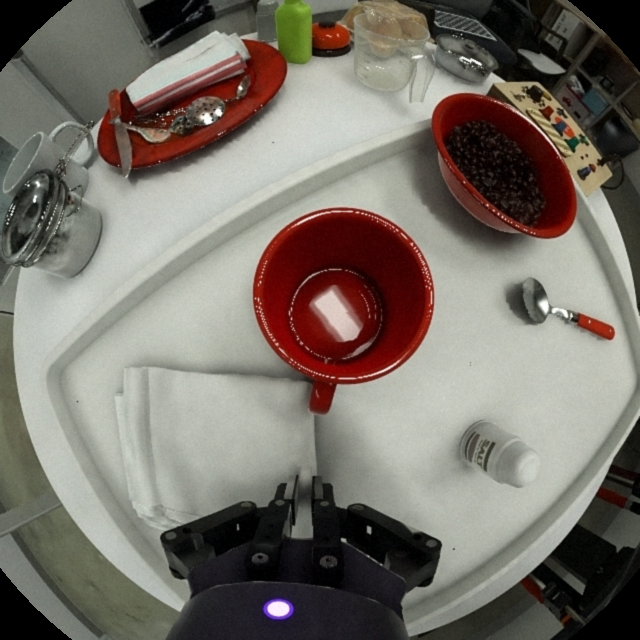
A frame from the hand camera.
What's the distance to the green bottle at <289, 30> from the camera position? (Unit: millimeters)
About 202 millimeters.

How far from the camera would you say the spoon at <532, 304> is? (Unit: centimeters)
Close to 21.0 centimeters.

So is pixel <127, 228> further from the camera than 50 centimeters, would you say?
No.

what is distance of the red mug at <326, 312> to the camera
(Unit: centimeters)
About 21.0 centimeters.

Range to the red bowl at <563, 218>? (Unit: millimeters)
Depth: 173 millimeters.

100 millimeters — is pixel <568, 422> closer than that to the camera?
No.

